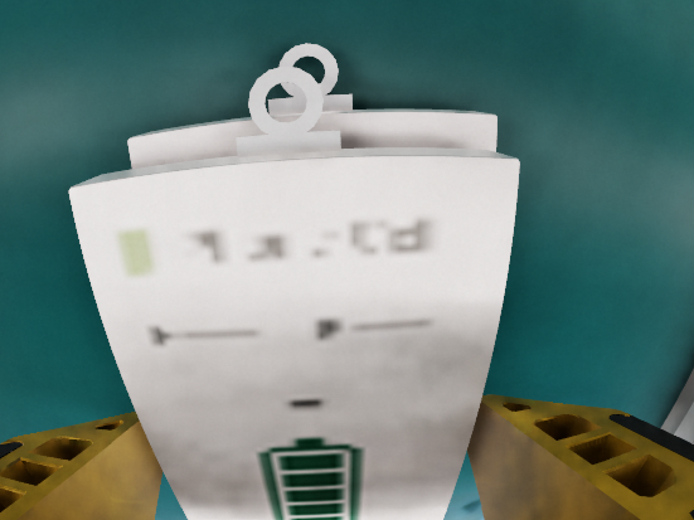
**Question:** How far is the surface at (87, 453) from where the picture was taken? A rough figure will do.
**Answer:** 2 inches

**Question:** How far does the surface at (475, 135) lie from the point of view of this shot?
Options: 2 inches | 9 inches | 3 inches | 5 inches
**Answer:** 3 inches

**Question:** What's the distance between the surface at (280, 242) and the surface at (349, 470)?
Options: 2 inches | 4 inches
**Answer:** 2 inches

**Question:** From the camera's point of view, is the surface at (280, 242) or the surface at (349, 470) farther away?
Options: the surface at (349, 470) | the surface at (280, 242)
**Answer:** the surface at (349, 470)

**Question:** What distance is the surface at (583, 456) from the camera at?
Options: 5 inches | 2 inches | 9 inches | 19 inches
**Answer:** 2 inches

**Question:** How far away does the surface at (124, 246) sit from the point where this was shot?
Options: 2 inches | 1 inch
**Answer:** 2 inches

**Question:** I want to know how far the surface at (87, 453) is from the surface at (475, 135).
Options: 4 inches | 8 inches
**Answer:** 4 inches

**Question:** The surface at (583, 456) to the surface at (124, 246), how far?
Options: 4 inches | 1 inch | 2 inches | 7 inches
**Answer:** 4 inches

